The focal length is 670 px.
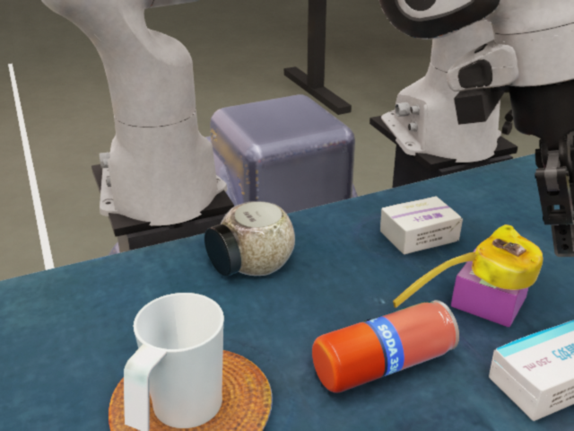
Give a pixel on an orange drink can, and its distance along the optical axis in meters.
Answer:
[357,362], 0.638 meters

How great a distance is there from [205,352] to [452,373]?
0.27 metres

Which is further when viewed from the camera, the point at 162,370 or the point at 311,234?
the point at 311,234

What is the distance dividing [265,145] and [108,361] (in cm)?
49.3

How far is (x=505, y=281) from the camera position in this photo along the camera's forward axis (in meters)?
0.72

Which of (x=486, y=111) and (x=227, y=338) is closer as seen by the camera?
(x=486, y=111)

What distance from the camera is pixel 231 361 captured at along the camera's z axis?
2.284 feet

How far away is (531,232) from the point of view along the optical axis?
0.92 meters

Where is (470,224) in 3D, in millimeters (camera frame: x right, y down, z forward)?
(255, 12, 933)

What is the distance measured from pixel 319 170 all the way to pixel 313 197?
0.05m

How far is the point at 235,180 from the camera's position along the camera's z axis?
1.15 meters

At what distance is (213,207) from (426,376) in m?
0.40

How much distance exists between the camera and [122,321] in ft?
2.48

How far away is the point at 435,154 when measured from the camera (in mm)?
1092

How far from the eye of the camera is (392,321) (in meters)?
0.67

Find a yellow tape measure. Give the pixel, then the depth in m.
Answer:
[498, 264], 0.721 m

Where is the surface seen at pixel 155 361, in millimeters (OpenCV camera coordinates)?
(-108, 120, 551)

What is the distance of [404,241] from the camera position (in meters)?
0.86

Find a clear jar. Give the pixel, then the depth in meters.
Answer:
(273, 226), 0.802 meters

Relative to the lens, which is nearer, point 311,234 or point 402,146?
point 311,234

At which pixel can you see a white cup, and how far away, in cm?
(186, 388), 58.9 cm
